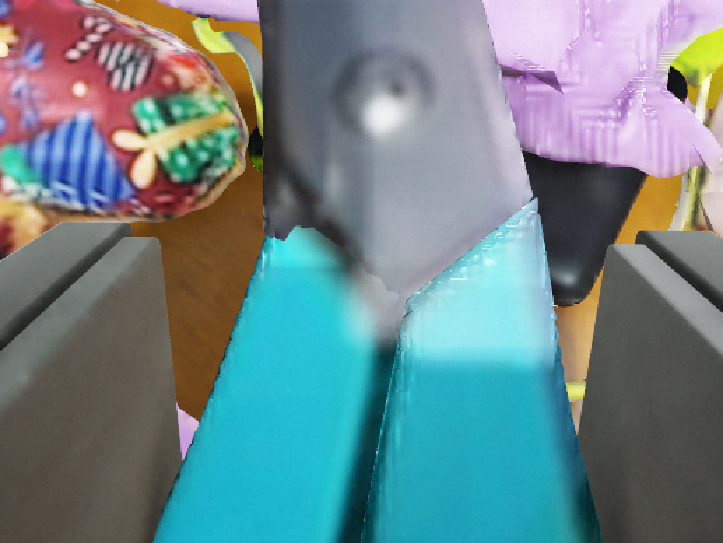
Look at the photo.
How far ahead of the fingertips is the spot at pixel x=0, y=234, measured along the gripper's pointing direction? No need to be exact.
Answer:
8 cm.
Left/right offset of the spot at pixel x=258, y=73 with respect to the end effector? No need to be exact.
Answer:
3 cm to the left.
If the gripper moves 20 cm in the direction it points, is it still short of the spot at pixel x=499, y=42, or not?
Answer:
No.
